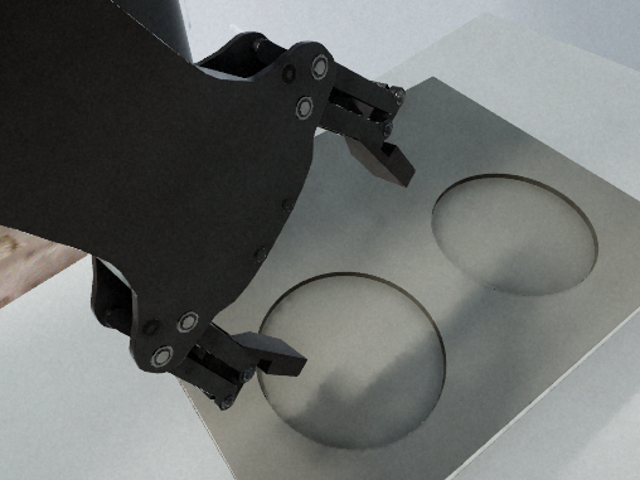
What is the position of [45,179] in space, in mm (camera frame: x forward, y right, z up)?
(81, -47, 10)

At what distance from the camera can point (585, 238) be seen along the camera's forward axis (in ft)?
0.821

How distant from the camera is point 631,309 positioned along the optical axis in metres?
0.222

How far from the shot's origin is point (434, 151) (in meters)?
0.287

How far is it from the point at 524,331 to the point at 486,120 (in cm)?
14.4

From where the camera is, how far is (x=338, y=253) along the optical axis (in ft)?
0.792

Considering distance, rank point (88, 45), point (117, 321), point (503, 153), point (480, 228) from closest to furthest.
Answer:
point (88, 45), point (117, 321), point (480, 228), point (503, 153)

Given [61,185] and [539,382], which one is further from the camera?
[539,382]

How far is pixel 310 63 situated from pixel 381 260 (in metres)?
0.138

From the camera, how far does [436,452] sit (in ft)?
0.604

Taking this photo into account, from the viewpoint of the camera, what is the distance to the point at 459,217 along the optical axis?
0.259 meters

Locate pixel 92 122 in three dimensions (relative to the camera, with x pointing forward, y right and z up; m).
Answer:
(0.083, -0.040, 0.021)

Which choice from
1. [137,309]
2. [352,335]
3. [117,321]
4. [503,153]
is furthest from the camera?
[503,153]

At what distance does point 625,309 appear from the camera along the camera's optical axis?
0.222 m

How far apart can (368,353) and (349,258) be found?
49 mm

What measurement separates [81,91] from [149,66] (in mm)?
13

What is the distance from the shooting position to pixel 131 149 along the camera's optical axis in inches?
3.56

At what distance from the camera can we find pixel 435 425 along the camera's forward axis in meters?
0.190

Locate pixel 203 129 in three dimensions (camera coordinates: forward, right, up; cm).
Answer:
(10.1, -2.5, 2.3)

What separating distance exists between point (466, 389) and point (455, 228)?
8.7cm

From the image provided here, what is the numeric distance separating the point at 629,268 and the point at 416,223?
0.098 meters

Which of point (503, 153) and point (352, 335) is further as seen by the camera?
point (503, 153)

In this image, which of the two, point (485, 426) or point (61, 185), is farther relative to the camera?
point (485, 426)
